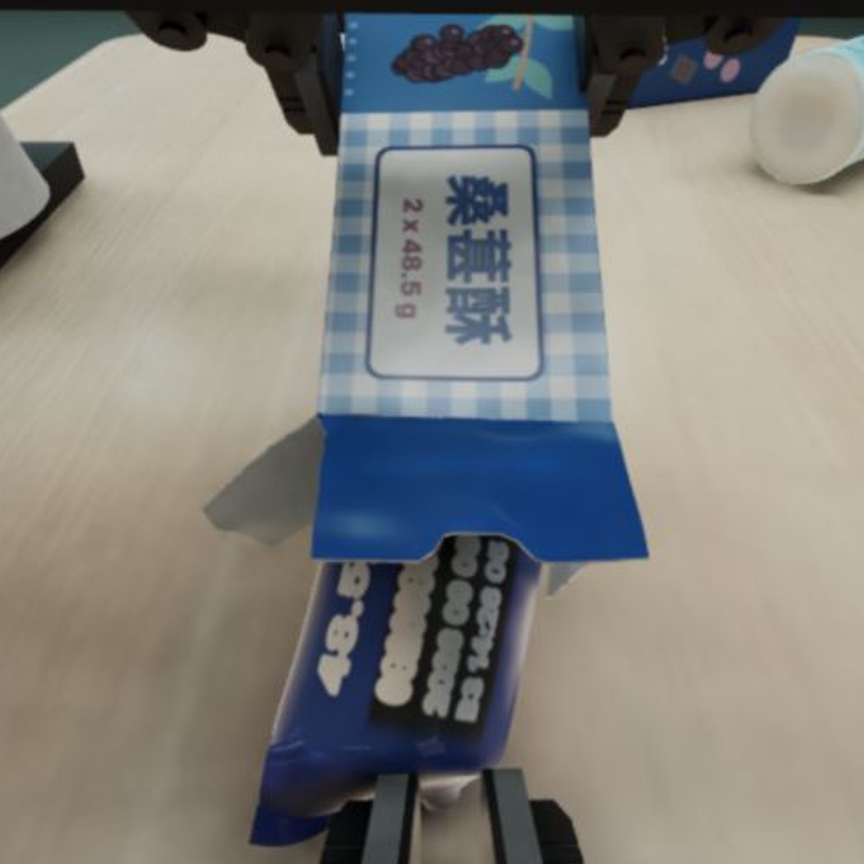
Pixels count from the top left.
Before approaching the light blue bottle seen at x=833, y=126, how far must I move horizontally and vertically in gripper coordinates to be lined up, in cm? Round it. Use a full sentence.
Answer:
The alignment correction needed for the light blue bottle seen at x=833, y=126 in the gripper frame is 20 cm to the right and 19 cm up.
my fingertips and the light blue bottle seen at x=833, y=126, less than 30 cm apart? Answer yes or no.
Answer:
No
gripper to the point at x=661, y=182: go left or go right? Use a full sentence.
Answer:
To center on the point at x=661, y=182, the arm must translate right.
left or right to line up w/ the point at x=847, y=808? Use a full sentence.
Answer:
Horizontally, the point at x=847, y=808 is offset from the gripper to the right.
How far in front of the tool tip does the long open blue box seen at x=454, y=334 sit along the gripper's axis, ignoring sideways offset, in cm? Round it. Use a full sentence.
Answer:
The approach-axis offset between the TCP and the long open blue box seen at x=454, y=334 is 4 cm.
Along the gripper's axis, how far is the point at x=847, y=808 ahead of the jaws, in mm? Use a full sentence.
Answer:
The point at x=847, y=808 lies ahead of the gripper tips, along the gripper axis, by 26 mm.
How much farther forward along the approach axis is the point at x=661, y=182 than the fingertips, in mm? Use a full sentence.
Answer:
For the fingertips to be even with the point at x=661, y=182, the arm must advance 331 mm.
